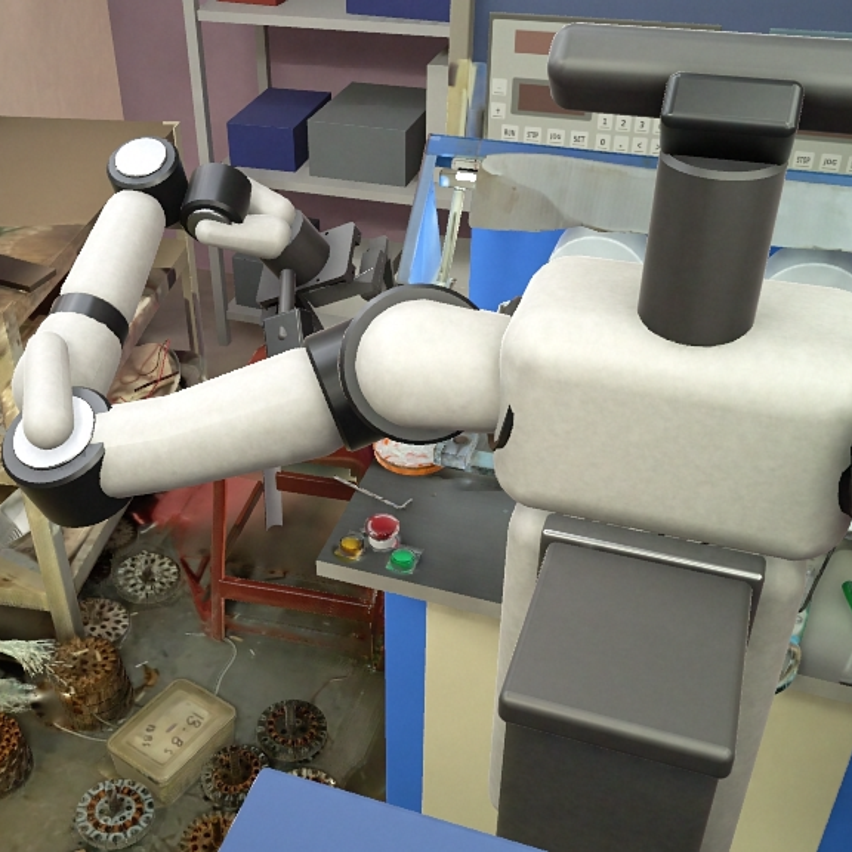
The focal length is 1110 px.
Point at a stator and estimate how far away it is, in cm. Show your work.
Pixel: (107, 802)
Edge pixels: (75, 813), (155, 813)
Size in the image = 155 − 75 = 80 px
True size ≈ 13.8 cm
Distance from the camera = focal length × true size ÷ size in the image = 1110 × 13.8 ÷ 80 = 191.5 cm
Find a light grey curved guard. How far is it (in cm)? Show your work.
Pixel: (617, 194)
Edge pixels: (560, 229), (564, 157)
Size in the image = √((564 − 560)² + (229 − 157)²) = 72 px
True size ≈ 8.8 cm
Distance from the camera = focal length × true size ÷ size in the image = 1110 × 8.8 ÷ 72 = 135.7 cm
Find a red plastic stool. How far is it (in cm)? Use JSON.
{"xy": [275, 479], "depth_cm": 248.0}
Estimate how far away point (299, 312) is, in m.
0.970
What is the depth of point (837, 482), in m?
0.574
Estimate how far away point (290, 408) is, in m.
0.752
